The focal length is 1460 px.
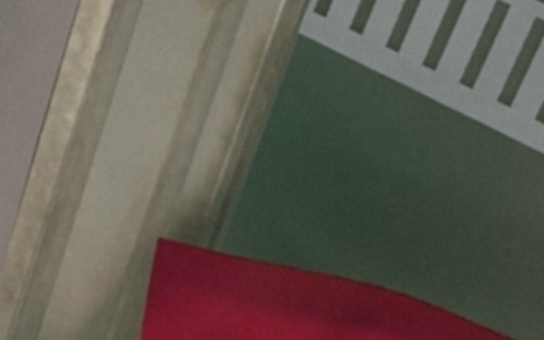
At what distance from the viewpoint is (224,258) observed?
0.417 meters

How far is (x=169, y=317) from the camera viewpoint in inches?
16.67

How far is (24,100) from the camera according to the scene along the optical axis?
42.9 centimetres

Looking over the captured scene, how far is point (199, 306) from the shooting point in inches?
16.56

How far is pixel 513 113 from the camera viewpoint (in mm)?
393
